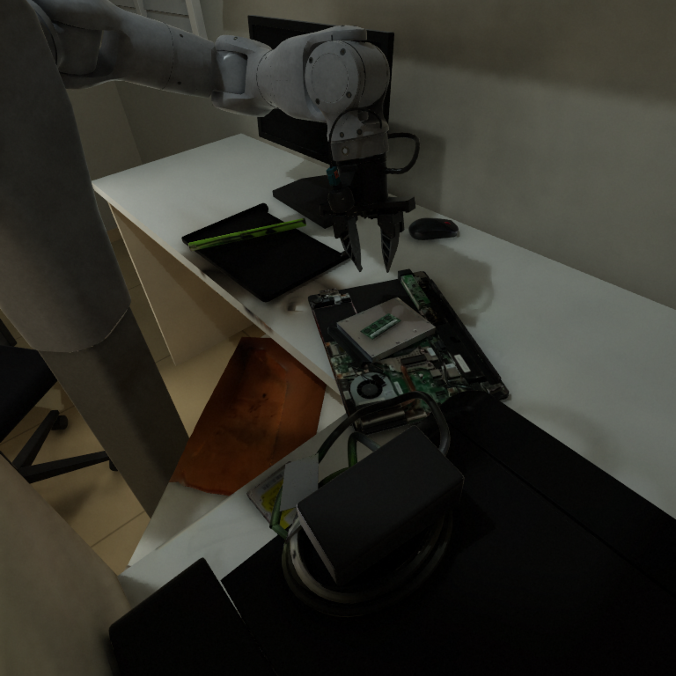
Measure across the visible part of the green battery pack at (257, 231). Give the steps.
Real size ≈ 26.6 cm
Opposite edges: (189, 247), (306, 221)
Size in the image = √((306 − 189)² + (247 − 221)²) = 120 px
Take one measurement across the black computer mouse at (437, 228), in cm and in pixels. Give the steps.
Real size ≈ 11.0 cm
Opposite edges: (408, 228), (458, 228)
Size in the image = 458 − 408 = 50 px
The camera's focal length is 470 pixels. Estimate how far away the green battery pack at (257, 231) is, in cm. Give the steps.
Depth = focal length × real size / size in the image = 470 × 26.6 / 120 = 104.2 cm
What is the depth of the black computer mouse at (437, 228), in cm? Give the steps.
Depth = focal length × real size / size in the image = 470 × 11.0 / 50 = 103.4 cm
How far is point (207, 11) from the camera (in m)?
1.463
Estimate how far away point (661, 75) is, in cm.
67.5
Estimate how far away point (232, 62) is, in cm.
77.0
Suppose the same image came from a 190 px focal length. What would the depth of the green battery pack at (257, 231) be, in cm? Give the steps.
Depth = focal length × real size / size in the image = 190 × 26.6 / 120 = 42.1 cm
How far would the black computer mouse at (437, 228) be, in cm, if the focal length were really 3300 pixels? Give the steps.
Depth = focal length × real size / size in the image = 3300 × 11.0 / 50 = 726.0 cm
